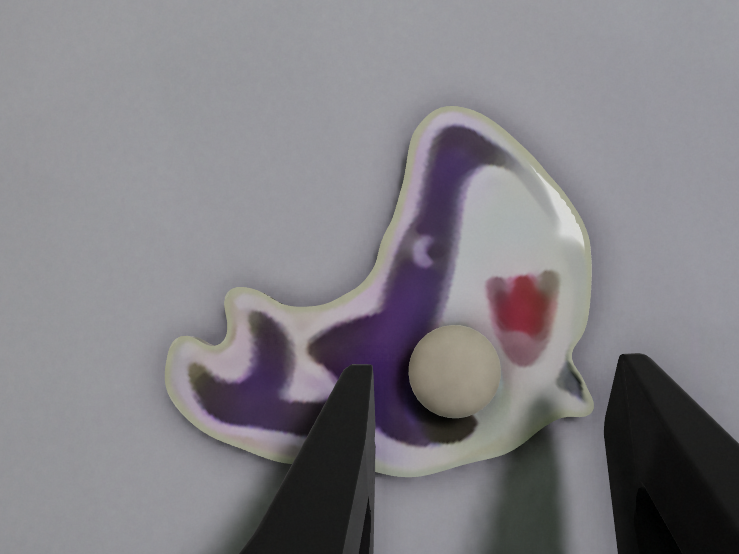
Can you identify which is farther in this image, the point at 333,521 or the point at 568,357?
the point at 568,357

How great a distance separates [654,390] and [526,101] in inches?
2.34

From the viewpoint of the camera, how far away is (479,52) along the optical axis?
0.428ft

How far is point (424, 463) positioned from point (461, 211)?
0.037 metres

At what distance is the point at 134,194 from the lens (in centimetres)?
13.1

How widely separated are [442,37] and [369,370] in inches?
2.39

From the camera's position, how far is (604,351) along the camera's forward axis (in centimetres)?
12.5

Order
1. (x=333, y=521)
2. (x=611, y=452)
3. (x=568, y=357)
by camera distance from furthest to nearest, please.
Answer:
1. (x=568, y=357)
2. (x=611, y=452)
3. (x=333, y=521)

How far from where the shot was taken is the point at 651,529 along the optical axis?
0.291 feet

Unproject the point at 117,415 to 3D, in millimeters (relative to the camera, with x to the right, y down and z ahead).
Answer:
(-38, 21, 128)

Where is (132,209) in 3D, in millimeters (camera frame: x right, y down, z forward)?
(-37, -11, 131)

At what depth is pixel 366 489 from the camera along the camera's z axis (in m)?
0.086

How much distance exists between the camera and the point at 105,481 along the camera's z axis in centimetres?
12.7

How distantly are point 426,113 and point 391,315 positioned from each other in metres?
0.033

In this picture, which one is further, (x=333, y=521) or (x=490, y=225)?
(x=490, y=225)

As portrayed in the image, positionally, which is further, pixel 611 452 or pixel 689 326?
pixel 689 326

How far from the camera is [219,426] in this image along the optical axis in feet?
0.402

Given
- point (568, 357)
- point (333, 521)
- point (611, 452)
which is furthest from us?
point (568, 357)

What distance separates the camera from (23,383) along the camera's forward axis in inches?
5.07

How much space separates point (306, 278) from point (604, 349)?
47mm

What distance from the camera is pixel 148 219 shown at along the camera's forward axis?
130 mm

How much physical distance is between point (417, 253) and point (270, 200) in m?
0.025

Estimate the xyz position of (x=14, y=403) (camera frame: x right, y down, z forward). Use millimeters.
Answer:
(-53, 19, 128)
